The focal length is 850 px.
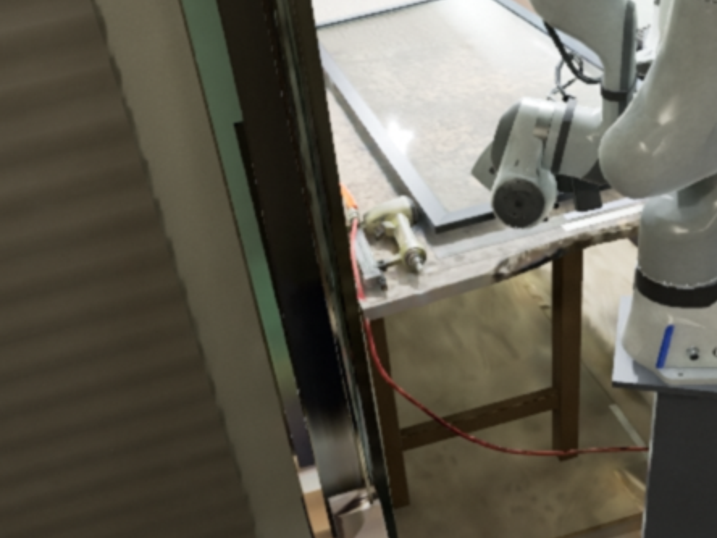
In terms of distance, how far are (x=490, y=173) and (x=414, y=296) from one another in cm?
27.1

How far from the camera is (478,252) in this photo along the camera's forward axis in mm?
1532

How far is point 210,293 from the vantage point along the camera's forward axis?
4.962ft

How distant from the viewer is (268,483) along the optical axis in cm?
180.7

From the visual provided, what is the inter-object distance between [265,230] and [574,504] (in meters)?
1.208

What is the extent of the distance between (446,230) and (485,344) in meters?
1.037

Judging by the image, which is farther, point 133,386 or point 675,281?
point 133,386

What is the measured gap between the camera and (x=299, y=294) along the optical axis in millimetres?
1255

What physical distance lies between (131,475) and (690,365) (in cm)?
106.6

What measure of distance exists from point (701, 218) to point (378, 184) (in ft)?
2.609

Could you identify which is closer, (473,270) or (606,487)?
(473,270)

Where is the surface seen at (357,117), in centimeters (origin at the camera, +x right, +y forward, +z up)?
(-0.3, 201.3, 36.0)

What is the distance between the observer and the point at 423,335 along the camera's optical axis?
2.617 m

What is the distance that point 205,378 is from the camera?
5.234 feet

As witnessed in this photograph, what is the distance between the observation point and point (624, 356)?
1250 mm

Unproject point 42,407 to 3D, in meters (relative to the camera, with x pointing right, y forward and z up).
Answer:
(-0.585, 1.538, -0.257)

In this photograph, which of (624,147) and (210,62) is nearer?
(624,147)

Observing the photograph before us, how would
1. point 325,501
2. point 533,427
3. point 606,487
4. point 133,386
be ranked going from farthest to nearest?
point 533,427, point 606,487, point 133,386, point 325,501

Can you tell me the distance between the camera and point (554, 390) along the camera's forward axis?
2.036 metres

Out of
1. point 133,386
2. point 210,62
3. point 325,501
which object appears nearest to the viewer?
point 210,62

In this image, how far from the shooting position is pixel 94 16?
1.194 meters

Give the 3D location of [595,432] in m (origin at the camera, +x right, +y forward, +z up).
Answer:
(0.604, 2.213, -0.418)

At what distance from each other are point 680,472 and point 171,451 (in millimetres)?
930
